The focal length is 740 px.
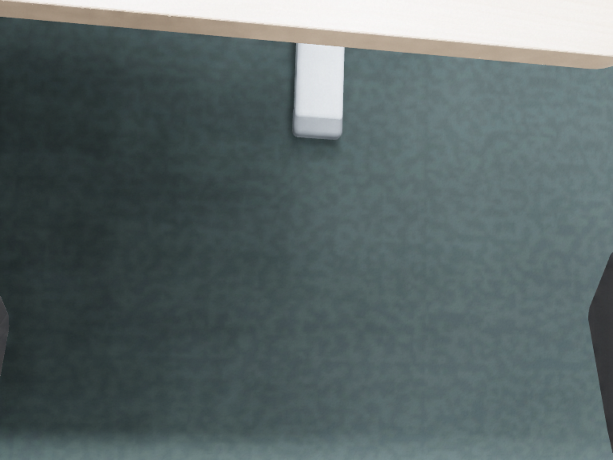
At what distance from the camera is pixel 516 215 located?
96.3 centimetres

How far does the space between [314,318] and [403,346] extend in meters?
0.118

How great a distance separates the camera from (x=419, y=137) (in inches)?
37.55

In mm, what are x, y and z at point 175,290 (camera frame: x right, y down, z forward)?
(-157, 72, 883)

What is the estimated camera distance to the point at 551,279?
3.150ft

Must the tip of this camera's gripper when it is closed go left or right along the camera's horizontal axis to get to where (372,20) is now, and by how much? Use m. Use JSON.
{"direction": "right", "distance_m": 0.027}

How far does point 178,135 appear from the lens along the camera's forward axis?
905 millimetres

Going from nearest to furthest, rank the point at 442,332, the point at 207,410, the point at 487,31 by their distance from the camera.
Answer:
the point at 487,31 → the point at 207,410 → the point at 442,332

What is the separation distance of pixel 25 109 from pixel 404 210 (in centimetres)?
48.0

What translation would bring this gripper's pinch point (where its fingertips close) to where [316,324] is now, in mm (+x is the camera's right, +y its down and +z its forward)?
(14, 108, 797)

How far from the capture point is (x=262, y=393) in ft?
2.906

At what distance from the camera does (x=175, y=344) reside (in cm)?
87.6

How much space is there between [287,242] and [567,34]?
0.641 m

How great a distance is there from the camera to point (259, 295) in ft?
2.947

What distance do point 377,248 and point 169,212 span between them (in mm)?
261

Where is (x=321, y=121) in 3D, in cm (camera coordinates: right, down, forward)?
(1.8, -13.4, 90.8)

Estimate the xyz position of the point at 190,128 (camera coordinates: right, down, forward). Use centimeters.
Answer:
(-14.3, -12.5, 90.8)

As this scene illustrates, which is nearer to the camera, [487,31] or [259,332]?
[487,31]

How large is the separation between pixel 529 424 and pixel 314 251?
352 millimetres

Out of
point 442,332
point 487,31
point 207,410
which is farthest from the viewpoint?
point 442,332

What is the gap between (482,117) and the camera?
97.1cm

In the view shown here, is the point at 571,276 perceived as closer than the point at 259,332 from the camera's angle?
No

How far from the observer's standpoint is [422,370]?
3.017ft

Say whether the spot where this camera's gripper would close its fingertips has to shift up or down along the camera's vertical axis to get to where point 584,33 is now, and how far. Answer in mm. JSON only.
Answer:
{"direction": "up", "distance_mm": 86}

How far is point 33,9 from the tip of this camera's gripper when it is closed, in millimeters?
203

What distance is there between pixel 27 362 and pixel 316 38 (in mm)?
690

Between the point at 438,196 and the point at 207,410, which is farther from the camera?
the point at 438,196
